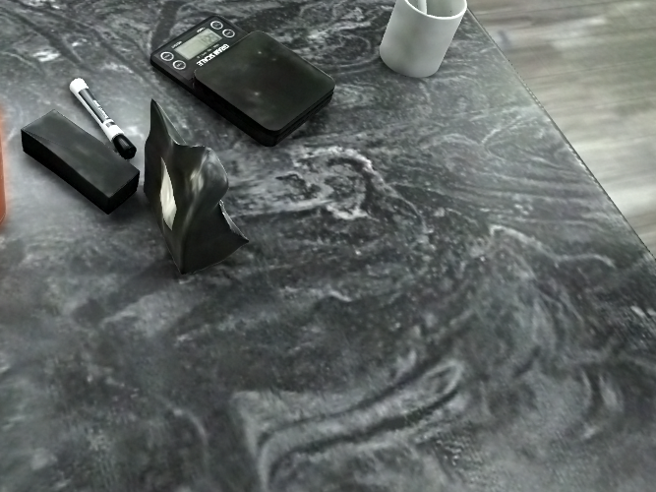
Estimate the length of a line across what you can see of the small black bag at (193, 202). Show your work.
True size ≈ 16.9 cm
Opposite edges: (150, 100), (219, 262)
Size in pixels = sqrt((219 - 150)^2 + (262 - 100)^2) = 176 px
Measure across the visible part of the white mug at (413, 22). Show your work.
True size ≈ 8.1 cm
Opposite edges: (392, 12), (452, 40)
Size in pixels = sqrt((452 - 392)^2 + (40 - 12)^2) = 66 px
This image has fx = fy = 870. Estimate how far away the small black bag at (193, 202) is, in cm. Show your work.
Depth = focal length * true size / size in pixels = 870 * 16.9 / 176 = 83.5 cm
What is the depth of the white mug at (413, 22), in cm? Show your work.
Depth = focal length * true size / size in pixels = 870 * 8.1 / 66 = 106.8 cm
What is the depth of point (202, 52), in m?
1.05
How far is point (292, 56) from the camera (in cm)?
104.2
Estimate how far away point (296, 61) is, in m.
1.04
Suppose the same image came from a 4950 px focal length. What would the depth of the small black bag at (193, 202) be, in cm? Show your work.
Depth = focal length * true size / size in pixels = 4950 * 16.9 / 176 = 475.3 cm
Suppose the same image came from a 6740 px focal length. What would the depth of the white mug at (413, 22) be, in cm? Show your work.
Depth = focal length * true size / size in pixels = 6740 * 8.1 / 66 = 827.2 cm
